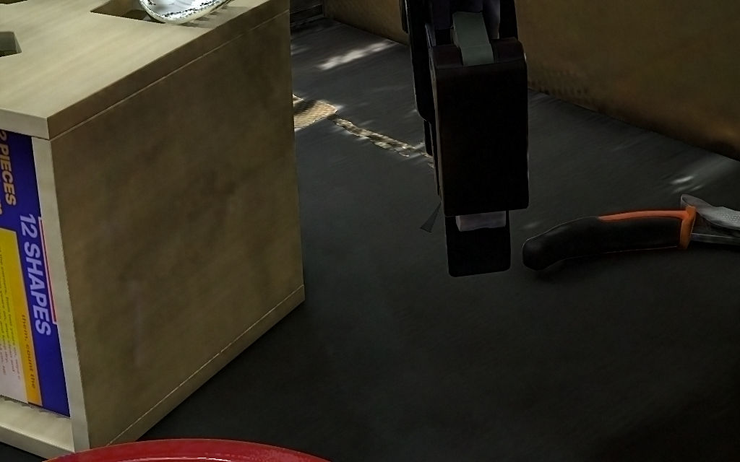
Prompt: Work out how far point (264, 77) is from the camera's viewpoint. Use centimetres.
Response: 56.8

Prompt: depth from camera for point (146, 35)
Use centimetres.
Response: 52.6

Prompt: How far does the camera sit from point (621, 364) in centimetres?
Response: 58.2

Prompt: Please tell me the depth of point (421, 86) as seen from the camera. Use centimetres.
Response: 47.3

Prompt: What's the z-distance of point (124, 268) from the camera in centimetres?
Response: 51.4

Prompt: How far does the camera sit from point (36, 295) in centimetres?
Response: 52.2

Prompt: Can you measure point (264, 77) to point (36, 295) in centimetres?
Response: 12.3

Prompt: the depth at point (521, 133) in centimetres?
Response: 44.0

